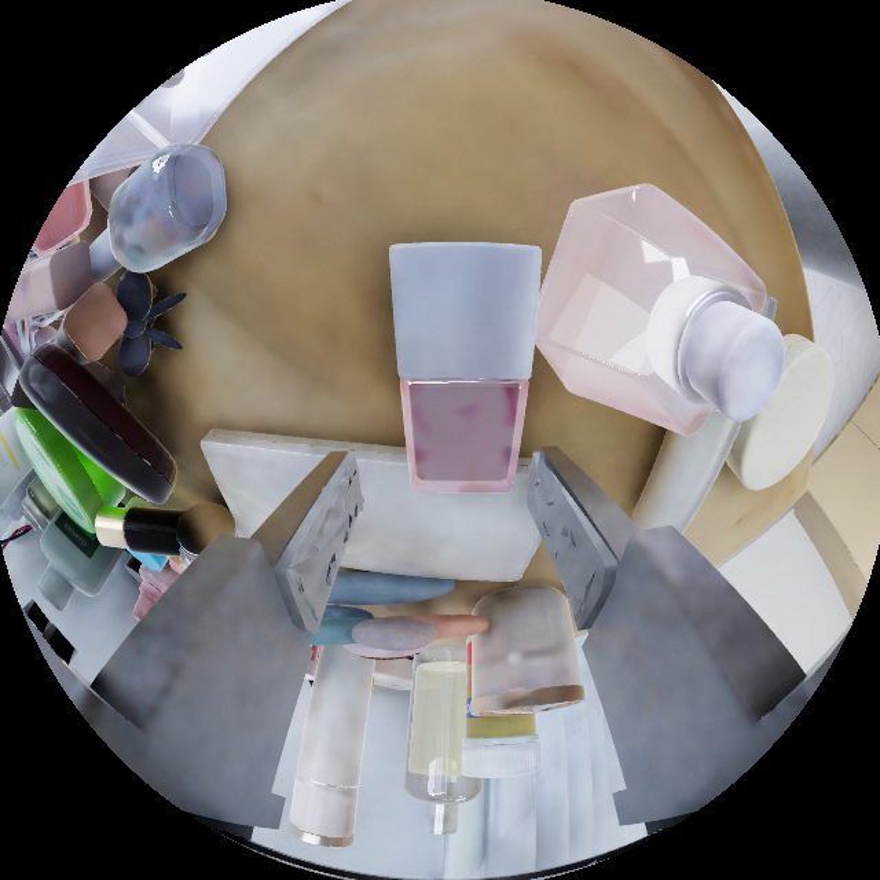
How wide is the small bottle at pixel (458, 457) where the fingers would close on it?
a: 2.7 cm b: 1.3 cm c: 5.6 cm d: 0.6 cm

a

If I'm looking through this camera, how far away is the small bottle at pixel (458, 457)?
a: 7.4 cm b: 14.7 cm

a

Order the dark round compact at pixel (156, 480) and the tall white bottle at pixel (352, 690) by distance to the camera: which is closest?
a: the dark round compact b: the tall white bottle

a

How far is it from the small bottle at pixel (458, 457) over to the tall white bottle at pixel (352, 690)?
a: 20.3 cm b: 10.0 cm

a

